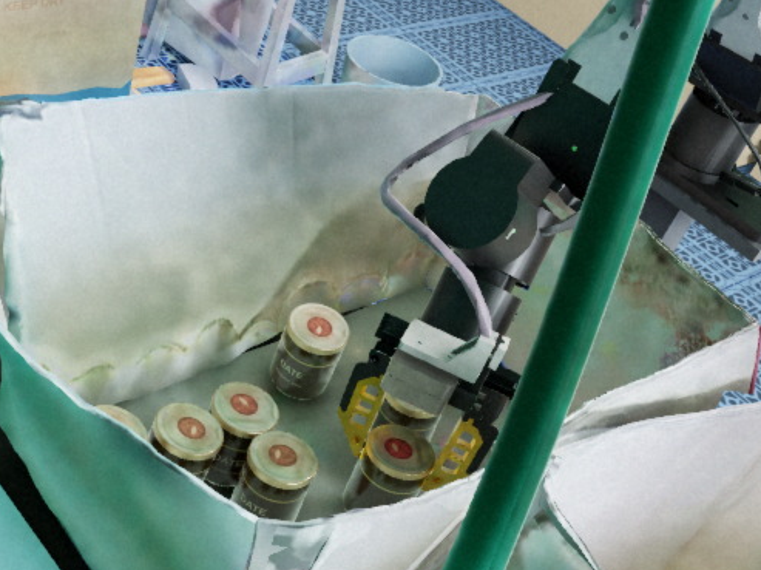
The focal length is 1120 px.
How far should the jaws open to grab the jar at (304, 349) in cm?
5 centimeters
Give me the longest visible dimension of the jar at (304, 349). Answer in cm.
8 centimeters
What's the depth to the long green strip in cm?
19 centimeters
